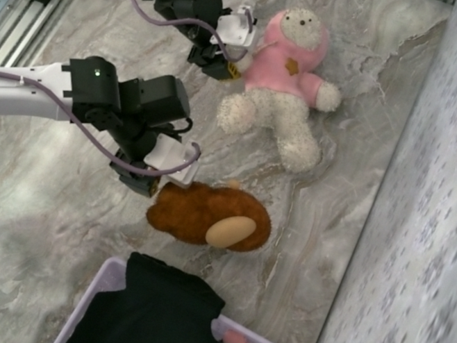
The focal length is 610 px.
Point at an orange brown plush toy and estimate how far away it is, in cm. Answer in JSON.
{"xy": [222, 212], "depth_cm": 91.3}
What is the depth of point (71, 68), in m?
0.777
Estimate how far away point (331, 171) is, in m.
1.107
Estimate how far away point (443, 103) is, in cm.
80.9
